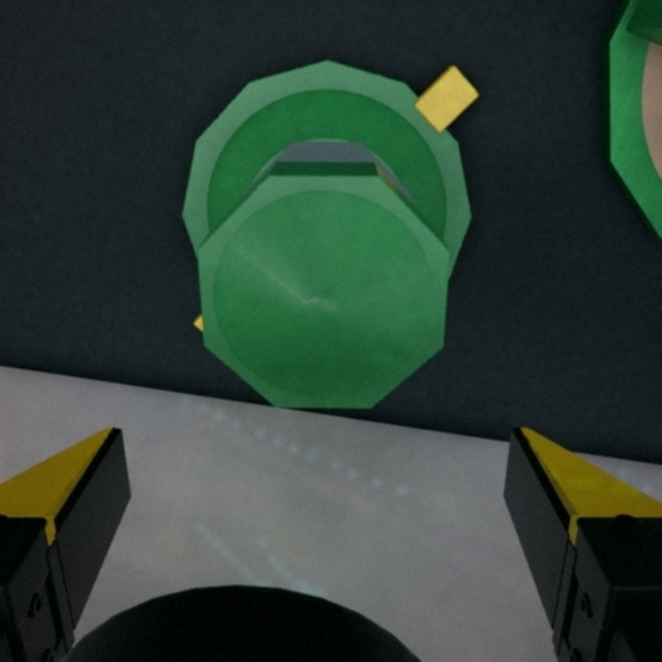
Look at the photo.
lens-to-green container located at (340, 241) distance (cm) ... 16
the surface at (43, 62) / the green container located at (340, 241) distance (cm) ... 15
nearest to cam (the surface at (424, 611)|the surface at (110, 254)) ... surface at (424, 611)
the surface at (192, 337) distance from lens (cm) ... 28
